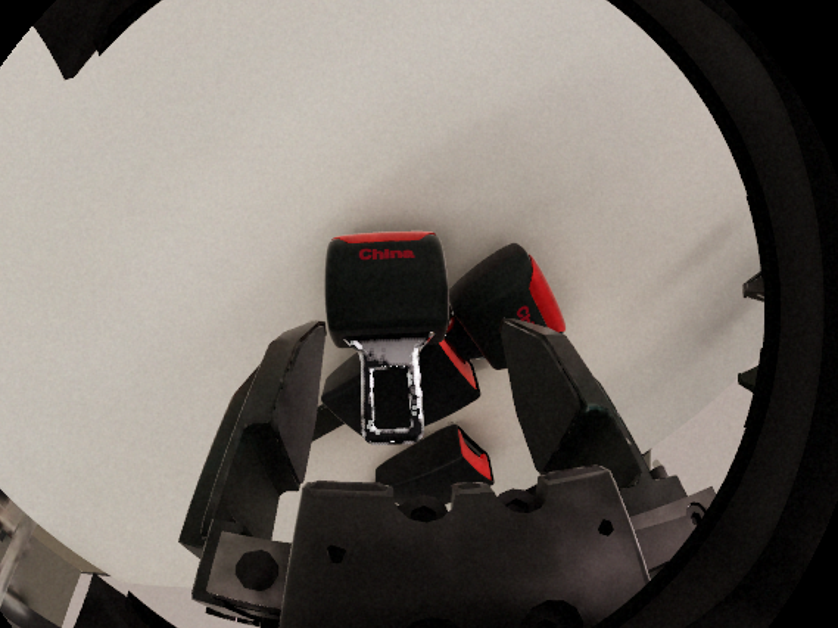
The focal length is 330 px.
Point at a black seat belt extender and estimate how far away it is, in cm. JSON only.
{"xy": [383, 308], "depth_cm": 11.8}
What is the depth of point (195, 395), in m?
0.20
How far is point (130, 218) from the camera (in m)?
0.13
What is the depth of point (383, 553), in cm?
2.4
